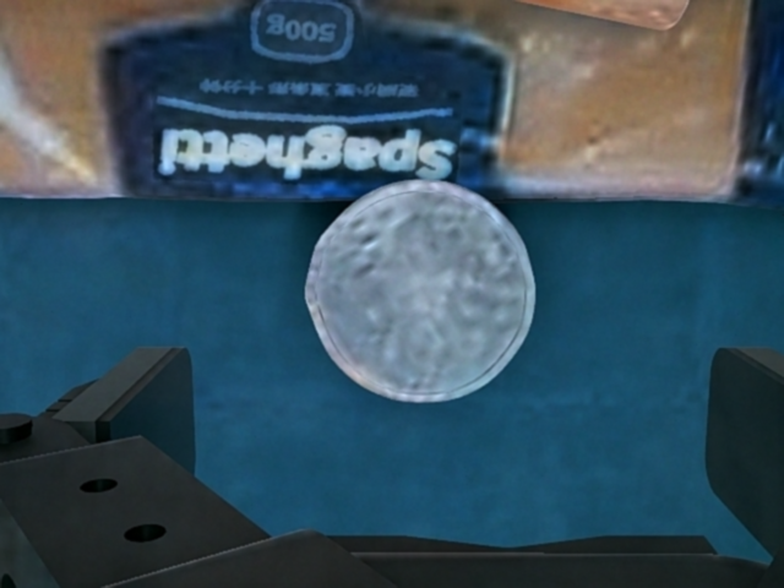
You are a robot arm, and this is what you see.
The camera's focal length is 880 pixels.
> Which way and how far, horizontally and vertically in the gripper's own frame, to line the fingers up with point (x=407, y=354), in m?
left: 0.005 metres and down: 0.017 metres
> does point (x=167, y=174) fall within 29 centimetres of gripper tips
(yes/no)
yes
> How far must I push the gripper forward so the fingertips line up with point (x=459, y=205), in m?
around 0.102 metres
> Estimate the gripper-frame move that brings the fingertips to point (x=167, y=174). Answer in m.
left: 0.069 metres, up: 0.031 metres and forward: 0.108 metres
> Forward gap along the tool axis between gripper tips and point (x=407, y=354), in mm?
around 102 millimetres
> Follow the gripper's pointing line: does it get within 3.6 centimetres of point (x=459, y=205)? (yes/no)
yes
